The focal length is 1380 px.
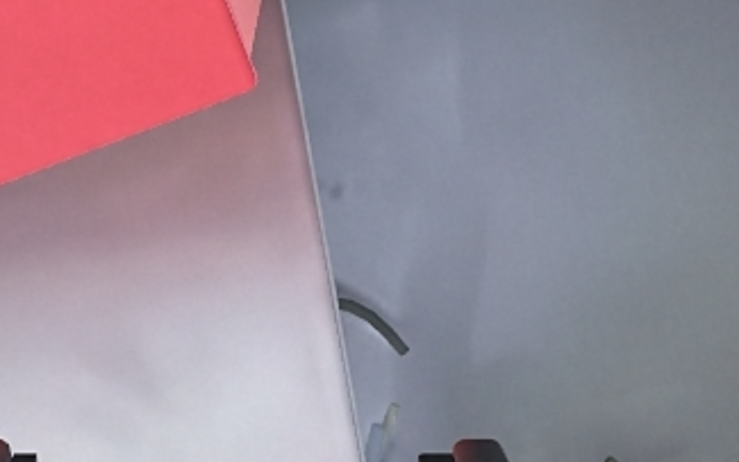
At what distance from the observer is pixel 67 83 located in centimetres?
18.3

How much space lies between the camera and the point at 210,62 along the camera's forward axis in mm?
183

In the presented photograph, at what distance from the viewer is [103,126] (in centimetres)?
18.5

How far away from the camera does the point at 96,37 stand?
7.14 inches

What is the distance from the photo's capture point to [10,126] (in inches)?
7.24
